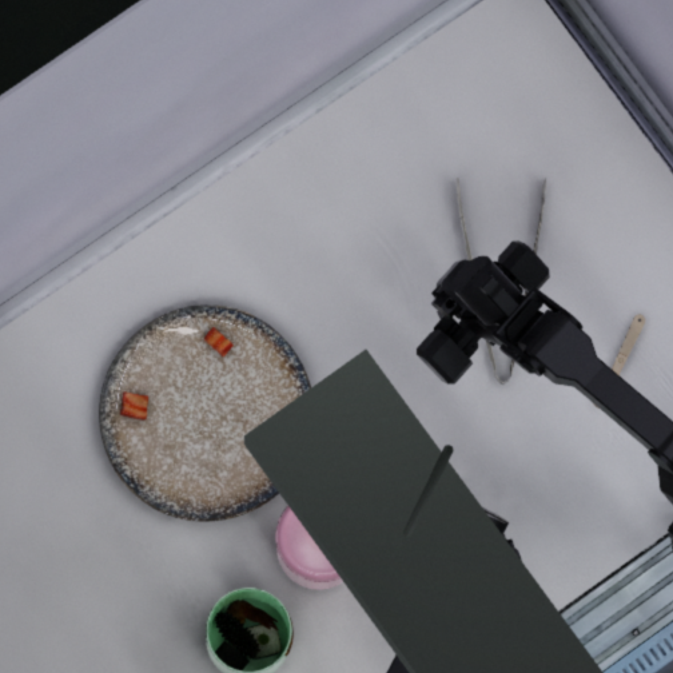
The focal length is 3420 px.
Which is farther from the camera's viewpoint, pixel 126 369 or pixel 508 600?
pixel 126 369

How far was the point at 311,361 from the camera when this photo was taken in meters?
4.388

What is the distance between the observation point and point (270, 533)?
14.277 feet

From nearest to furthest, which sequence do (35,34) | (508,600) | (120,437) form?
(508,600) → (120,437) → (35,34)

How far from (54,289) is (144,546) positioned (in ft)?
1.163

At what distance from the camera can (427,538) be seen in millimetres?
2358

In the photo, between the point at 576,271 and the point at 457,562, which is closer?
the point at 457,562

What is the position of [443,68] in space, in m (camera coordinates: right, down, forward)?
(0.140, -0.349, 4.453)

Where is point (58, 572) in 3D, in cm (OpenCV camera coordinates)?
(-35.3, 29.9, 433.6)

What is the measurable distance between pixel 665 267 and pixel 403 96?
0.405 meters

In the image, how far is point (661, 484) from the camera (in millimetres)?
3977

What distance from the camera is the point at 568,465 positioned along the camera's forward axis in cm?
437.6

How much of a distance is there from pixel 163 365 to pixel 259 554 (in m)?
0.271

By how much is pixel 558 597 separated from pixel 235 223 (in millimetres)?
634

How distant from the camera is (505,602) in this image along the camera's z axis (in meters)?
2.353

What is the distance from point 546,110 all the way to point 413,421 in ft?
6.952

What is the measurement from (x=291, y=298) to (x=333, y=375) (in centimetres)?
202.8

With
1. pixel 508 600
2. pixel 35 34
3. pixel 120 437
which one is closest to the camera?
pixel 508 600

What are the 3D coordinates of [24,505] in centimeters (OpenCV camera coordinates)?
(-39.6, 21.5, 434.8)

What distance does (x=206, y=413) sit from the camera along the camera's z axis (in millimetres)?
4360

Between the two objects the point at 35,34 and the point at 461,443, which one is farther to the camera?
the point at 35,34

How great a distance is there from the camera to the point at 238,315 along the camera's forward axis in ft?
14.338

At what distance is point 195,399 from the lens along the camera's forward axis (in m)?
4.362
